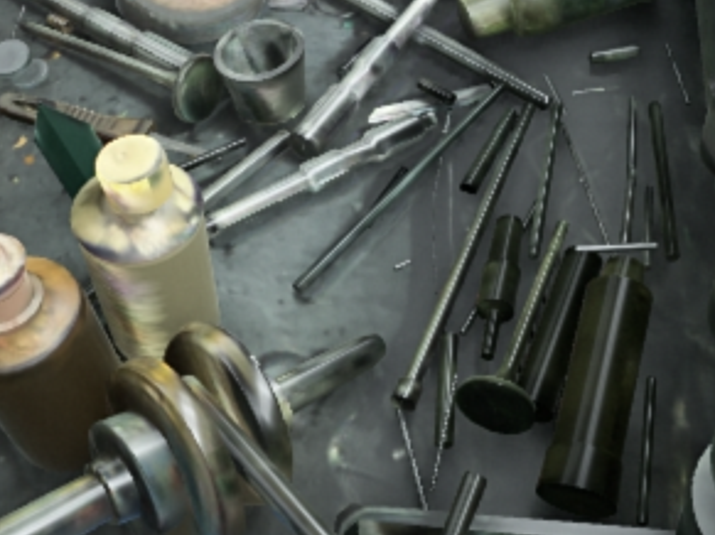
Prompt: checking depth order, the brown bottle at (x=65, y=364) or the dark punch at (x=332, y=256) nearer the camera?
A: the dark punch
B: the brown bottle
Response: B: the brown bottle

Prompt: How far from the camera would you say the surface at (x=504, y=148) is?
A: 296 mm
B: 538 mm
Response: B: 538 mm

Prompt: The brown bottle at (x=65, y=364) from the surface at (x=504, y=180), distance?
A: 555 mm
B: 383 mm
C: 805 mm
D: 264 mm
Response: D: 264 mm

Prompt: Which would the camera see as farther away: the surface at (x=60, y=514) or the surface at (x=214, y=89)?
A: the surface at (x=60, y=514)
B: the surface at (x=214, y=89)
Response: B: the surface at (x=214, y=89)

